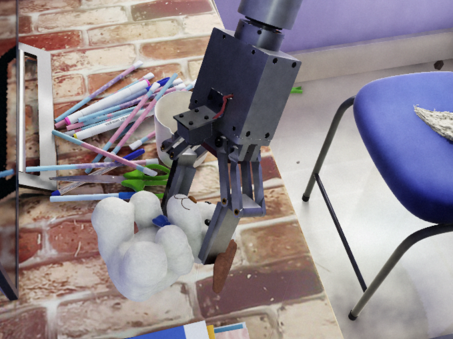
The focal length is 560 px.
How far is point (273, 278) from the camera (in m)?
0.699
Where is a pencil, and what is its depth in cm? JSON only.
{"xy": [103, 111], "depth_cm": 84.9}
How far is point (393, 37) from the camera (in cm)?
197.9
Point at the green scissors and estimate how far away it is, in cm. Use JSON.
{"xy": [131, 182], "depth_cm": 76.9}
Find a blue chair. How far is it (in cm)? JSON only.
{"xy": [419, 186], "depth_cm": 113.9}
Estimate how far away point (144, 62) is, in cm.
94.6
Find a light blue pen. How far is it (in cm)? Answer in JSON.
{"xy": [125, 194], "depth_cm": 76.3}
